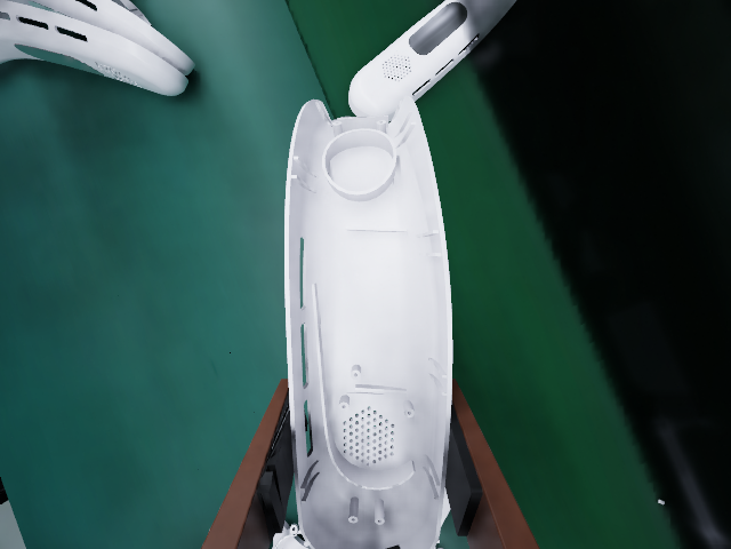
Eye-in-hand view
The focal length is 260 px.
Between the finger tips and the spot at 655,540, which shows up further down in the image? the spot at 655,540
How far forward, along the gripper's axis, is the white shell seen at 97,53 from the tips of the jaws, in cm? 16.6
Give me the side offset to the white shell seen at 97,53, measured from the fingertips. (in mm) 196 to the left
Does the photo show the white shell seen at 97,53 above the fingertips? yes
